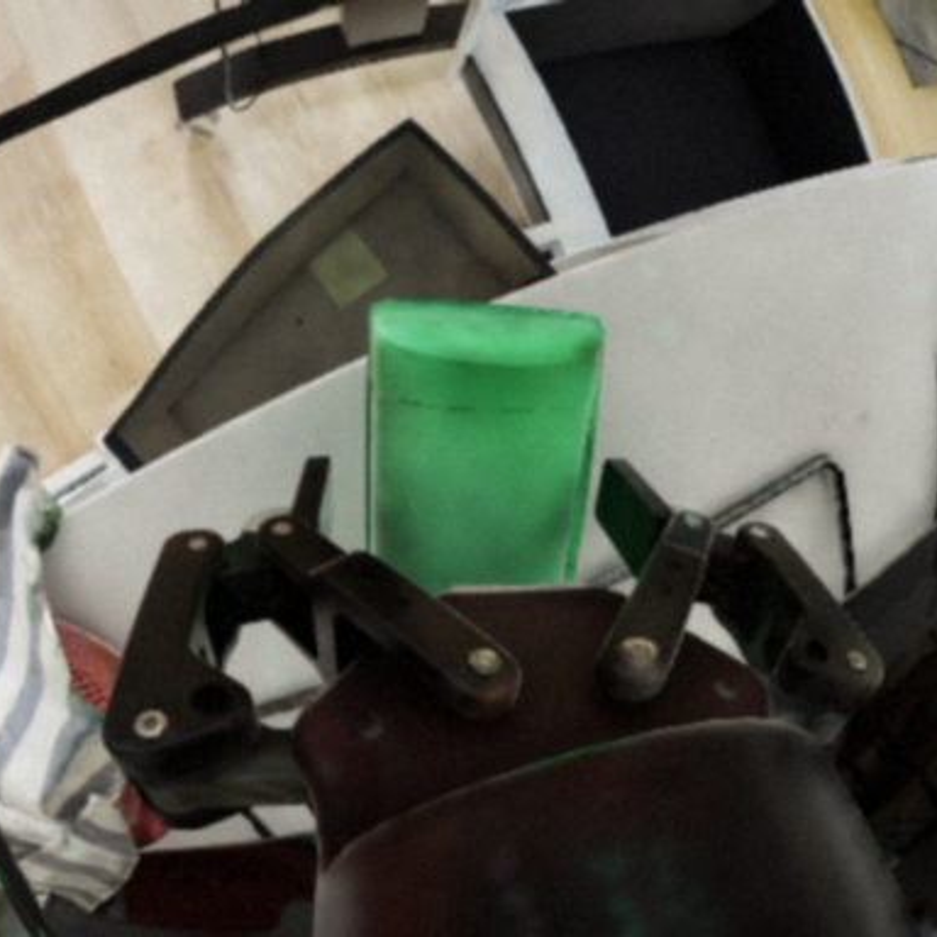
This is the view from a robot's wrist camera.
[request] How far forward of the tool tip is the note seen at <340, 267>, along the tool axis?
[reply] 28.7 centimeters
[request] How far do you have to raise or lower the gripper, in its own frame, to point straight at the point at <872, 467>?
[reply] down: 4.1 centimeters
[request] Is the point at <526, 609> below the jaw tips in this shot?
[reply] yes
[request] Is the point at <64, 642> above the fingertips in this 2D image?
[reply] no
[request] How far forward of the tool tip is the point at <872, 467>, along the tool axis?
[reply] 7.4 centimeters
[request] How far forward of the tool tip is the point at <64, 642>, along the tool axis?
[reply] 5.0 centimeters
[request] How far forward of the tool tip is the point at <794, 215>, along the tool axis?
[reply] 9.6 centimeters
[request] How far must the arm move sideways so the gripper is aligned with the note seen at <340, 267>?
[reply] left: 6.3 centimeters
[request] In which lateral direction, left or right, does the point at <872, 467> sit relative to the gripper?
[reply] right
